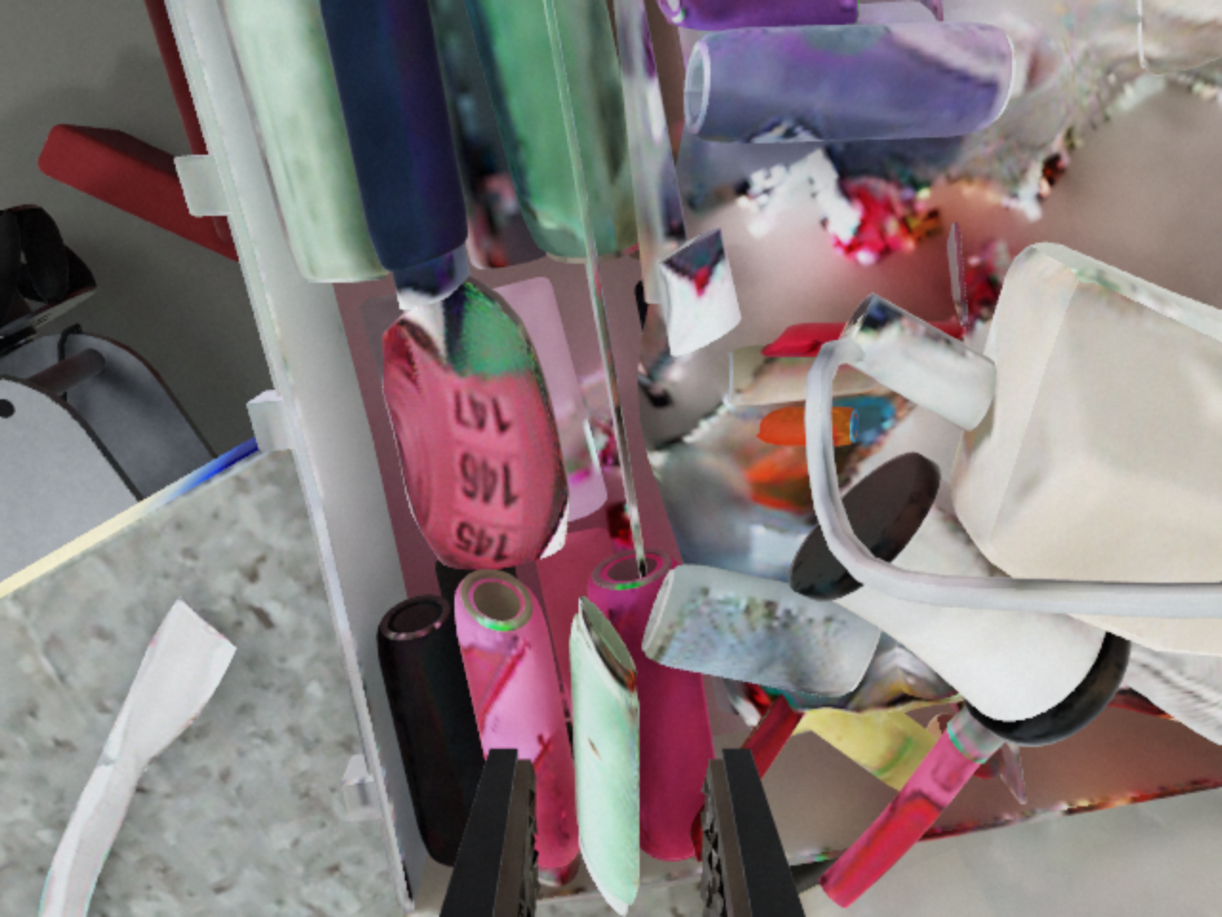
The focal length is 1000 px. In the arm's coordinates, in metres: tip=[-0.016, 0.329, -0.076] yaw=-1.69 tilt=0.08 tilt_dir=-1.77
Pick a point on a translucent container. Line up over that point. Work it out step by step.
Translucent container: at (739, 640)
Spot straight below the gripper: (612, 776)
Error right in the image: about 0.021 m
Error up in the image: about 0.019 m
Image right, in the arm's axes = (cos(yaw), sin(yaw)) = (cos(-1.69), sin(-1.69)) = (-0.119, -0.993)
Image up, in the arm's axes = (-sin(yaw), cos(yaw)) = (0.993, -0.119)
Move = error right * image right + error up * image up = 0.021 * (-0.119, -0.993) + 0.019 * (0.993, -0.119) = (0.016, -0.023) m
Goal = tip + move = (-0.016, 0.329) + (0.016, -0.023) = (0.000, 0.306) m
Distance to move = sqrt(0.016^2 + (-0.023)^2) = 0.028 m
Already lined up (within 0.02 m)? 0.028 >= 0.02, so no
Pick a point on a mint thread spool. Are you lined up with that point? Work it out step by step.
Mint thread spool: at (610, 826)
Spot straight below the gripper: (612, 776)
Error right in the image: about 0.000 m
Error up in the image: about -0.011 m
Image right, in the arm's axes = (cos(yaw), sin(yaw)) = (cos(-1.69), sin(-1.69)) = (-0.119, -0.993)
Image up, in the arm's axes = (-sin(yaw), cos(yaw)) = (0.993, -0.119)
Move = error right * image right + error up * image up = 0.000 * (-0.119, -0.993) + (-0.011) * (0.993, -0.119) = (-0.011, 0.001) m
Goal = tip + move = (-0.016, 0.329) + (-0.011, 0.001) = (-0.027, 0.330) m
Distance to move = sqrt((-0.011)^2 + 0.001^2) = 0.011 m
Lined up (within 0.02 m)? 0.011 < 0.02, so yes
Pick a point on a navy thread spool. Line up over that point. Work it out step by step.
Navy thread spool: at (407, 203)
Spot straight below the gripper: (612, 776)
Error right in the image: about -0.029 m
Error up in the image: about 0.087 m
Image right, in the arm's axes = (cos(yaw), sin(yaw)) = (cos(-1.69), sin(-1.69)) = (-0.119, -0.993)
Image up, in the arm's axes = (-sin(yaw), cos(yaw)) = (0.993, -0.119)
Move = error right * image right + error up * image up = -0.029 * (-0.119, -0.993) + 0.087 * (0.993, -0.119) = (0.090, 0.018) m
Goal = tip + move = (-0.016, 0.329) + (0.090, 0.018) = (0.074, 0.347) m
Distance to move = sqrt(0.090^2 + 0.018^2) = 0.092 m
Already lined up (within 0.02 m)? 0.092 >= 0.02, so no
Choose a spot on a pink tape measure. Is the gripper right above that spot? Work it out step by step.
Pink tape measure: at (512, 457)
Spot straight below the gripper: (612, 776)
Error right in the image: about -0.014 m
Error up in the image: about 0.050 m
Image right, in the arm's axes = (cos(yaw), sin(yaw)) = (cos(-1.69), sin(-1.69)) = (-0.119, -0.993)
Image up, in the arm's axes = (-sin(yaw), cos(yaw)) = (0.993, -0.119)
Move = error right * image right + error up * image up = -0.014 * (-0.119, -0.993) + 0.050 * (0.993, -0.119) = (0.051, 0.008) m
Goal = tip + move = (-0.016, 0.329) + (0.051, 0.008) = (0.035, 0.337) m
Distance to move = sqrt(0.051^2 + 0.008^2) = 0.052 m
Lined up (within 0.02 m)? 0.052 >= 0.02, so no
